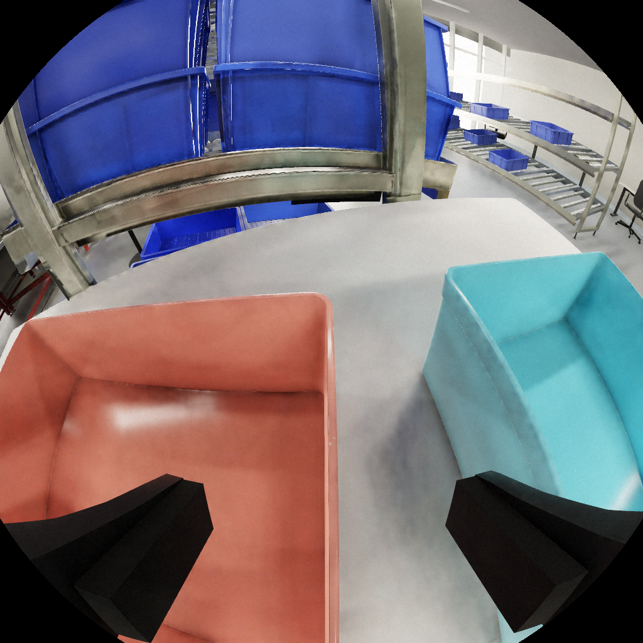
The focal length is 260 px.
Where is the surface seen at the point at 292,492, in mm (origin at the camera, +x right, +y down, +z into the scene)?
(-20, 117, 150)

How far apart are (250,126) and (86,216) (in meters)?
0.295

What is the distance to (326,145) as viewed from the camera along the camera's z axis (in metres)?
0.398

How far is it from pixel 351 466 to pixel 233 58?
1.738ft

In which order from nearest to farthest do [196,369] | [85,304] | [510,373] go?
[510,373], [196,369], [85,304]

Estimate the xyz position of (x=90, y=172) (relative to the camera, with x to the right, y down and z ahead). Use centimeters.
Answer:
(-38.6, -24.9, 25.8)

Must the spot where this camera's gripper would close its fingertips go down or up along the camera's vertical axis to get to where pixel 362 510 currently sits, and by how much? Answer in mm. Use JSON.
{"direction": "down", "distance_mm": 73}

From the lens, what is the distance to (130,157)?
0.918ft

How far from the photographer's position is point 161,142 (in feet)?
0.945

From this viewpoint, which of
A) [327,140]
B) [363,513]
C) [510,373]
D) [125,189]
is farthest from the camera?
[327,140]

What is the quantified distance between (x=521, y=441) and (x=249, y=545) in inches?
6.85

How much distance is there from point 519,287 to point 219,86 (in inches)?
19.05

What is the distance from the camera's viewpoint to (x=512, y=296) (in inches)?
6.47

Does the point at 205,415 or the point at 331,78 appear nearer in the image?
the point at 205,415

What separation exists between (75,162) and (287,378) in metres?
0.490

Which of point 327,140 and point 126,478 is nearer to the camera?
point 126,478

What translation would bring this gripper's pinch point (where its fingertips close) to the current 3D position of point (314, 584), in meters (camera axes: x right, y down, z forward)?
(-0.007, 0.116, 0.042)

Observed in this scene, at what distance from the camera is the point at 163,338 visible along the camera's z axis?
154mm

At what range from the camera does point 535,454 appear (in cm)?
7.1

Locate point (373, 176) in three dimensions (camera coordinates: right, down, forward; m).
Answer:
(0.089, -0.248, 0.392)

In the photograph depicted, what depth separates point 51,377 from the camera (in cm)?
17.1

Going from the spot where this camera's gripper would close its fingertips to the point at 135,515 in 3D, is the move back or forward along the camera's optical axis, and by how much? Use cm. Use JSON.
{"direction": "back", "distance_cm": 2.9}

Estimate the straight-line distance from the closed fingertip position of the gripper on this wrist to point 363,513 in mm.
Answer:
110

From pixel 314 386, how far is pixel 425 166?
1.599ft

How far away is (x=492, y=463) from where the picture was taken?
107 millimetres

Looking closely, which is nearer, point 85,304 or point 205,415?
point 205,415

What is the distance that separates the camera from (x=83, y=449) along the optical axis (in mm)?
160
